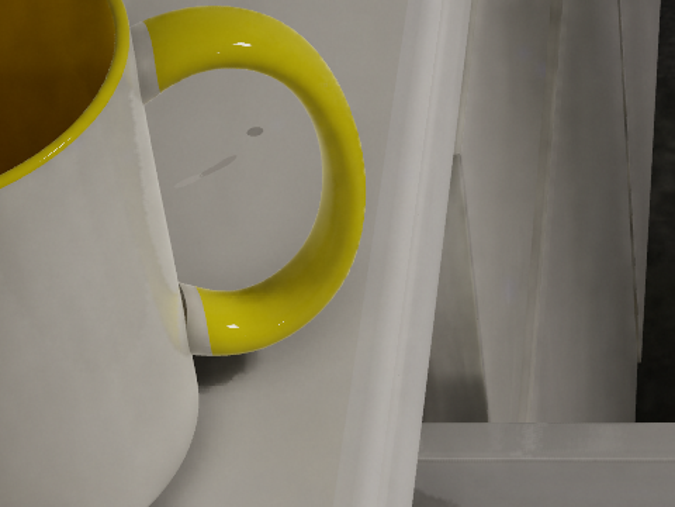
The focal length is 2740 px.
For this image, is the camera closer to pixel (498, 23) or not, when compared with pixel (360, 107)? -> no
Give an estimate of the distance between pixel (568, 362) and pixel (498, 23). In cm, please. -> 28.7
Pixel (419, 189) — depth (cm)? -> 58.7
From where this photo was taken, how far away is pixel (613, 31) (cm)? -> 136.5
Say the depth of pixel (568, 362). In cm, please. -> 104.8
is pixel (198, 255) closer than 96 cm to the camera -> yes
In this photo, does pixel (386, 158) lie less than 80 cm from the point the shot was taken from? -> yes
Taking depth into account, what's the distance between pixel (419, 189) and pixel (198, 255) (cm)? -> 5.0
